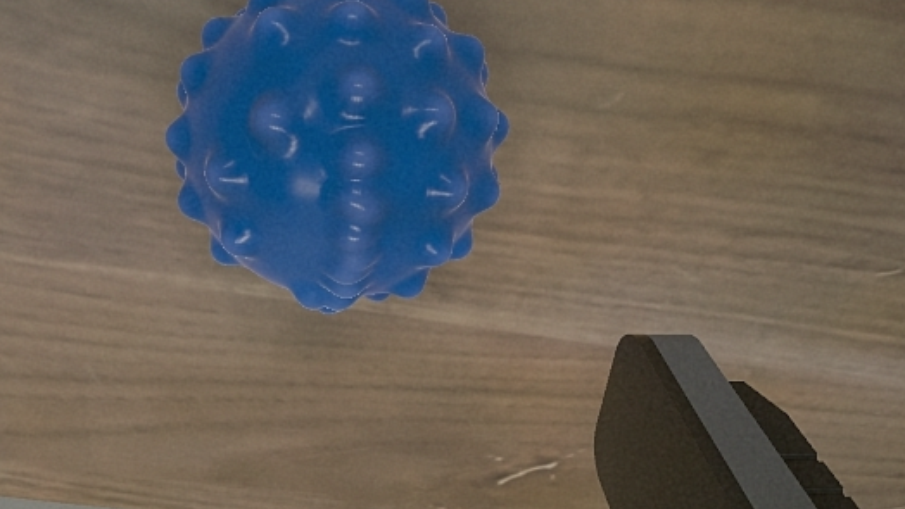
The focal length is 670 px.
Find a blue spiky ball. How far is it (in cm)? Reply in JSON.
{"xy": [311, 126], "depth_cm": 9.7}
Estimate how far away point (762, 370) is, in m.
0.200
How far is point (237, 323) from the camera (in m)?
0.187
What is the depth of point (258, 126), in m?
0.097
